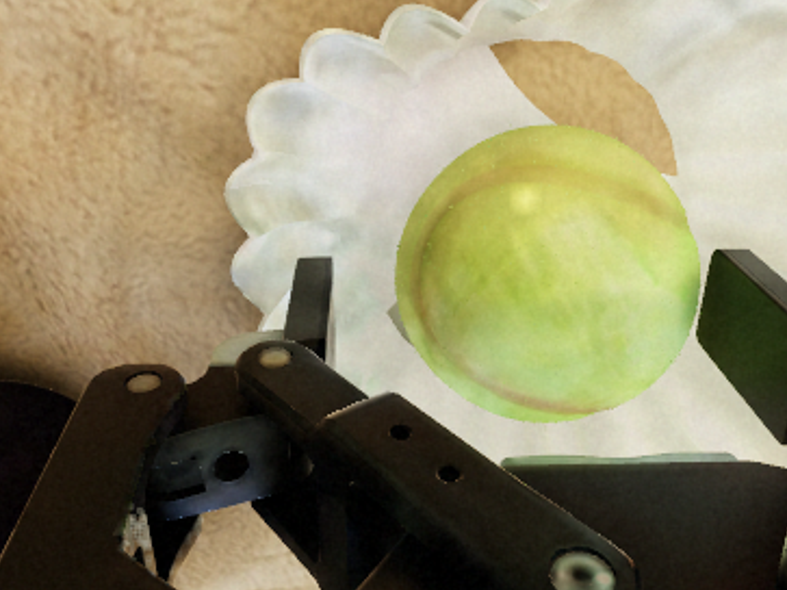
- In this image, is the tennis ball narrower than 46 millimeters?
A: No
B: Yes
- A
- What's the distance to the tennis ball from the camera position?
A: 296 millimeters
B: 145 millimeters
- B
